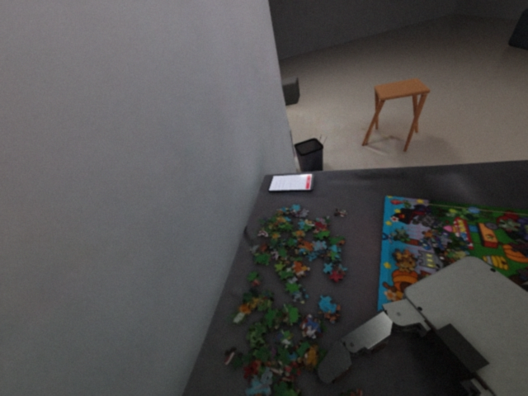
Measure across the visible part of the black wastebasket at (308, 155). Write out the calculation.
Real span: about 23.0 cm
Edge pixels: (297, 159), (323, 152)
Span in the image = sqrt((323 - 297)^2 + (159 - 152)^2) = 27 px
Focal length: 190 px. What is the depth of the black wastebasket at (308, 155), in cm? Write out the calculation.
Depth = focal length * real span / span in the image = 190 * 23.0 / 27 = 161.9 cm
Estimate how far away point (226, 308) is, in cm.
40.1
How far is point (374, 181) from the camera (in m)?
0.555
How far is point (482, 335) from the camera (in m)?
0.233
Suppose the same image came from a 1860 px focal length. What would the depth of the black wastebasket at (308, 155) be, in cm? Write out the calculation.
Depth = focal length * real span / span in the image = 1860 * 23.0 / 27 = 1584.4 cm
